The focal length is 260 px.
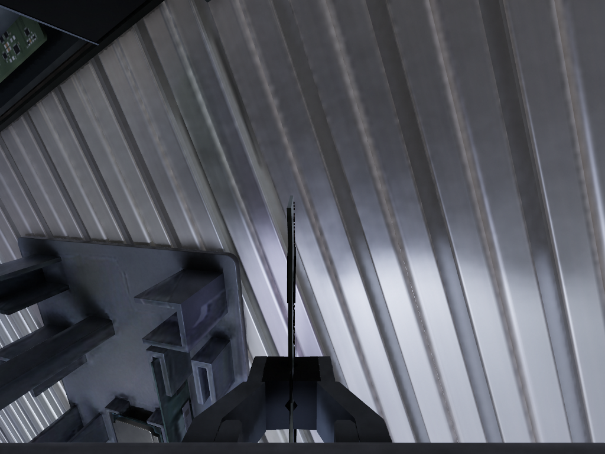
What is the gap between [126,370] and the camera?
22.2 cm

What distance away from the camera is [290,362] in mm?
94

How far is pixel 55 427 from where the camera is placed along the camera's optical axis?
0.242 meters

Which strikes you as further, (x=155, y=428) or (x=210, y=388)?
(x=155, y=428)

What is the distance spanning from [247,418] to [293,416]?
0.018 meters

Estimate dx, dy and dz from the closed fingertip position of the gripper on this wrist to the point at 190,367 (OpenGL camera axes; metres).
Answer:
(-0.081, -0.047, -0.089)

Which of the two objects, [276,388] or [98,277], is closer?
[276,388]

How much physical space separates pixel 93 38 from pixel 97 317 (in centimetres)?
20.0

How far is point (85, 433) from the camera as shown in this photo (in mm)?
237

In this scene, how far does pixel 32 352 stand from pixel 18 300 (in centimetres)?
4.5

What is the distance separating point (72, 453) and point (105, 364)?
229mm

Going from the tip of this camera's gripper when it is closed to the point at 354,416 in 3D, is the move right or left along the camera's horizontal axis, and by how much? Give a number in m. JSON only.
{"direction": "right", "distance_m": 0.018}

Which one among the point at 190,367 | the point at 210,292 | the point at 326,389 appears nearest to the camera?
the point at 326,389

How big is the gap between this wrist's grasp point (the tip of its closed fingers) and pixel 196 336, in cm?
6.7

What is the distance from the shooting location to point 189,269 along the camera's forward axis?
0.571 ft

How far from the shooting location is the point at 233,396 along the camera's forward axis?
80 mm

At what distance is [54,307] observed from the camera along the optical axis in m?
0.228

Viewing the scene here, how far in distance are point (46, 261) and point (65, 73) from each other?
5.41 inches

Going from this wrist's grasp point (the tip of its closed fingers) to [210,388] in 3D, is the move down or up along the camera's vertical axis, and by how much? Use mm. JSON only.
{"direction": "down", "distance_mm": 44}

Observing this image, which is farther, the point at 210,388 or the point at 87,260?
the point at 87,260

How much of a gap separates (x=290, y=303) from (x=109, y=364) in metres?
0.234

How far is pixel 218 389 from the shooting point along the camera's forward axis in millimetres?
168

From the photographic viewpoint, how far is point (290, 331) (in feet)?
0.299

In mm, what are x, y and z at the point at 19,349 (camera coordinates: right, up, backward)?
(-224, -97, -205)

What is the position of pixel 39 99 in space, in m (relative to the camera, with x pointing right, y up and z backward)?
(-0.179, 0.087, -0.176)

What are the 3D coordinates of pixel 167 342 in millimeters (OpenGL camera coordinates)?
(-74, -64, -142)

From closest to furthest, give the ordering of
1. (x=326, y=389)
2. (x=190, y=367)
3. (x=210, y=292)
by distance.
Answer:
(x=326, y=389) < (x=210, y=292) < (x=190, y=367)
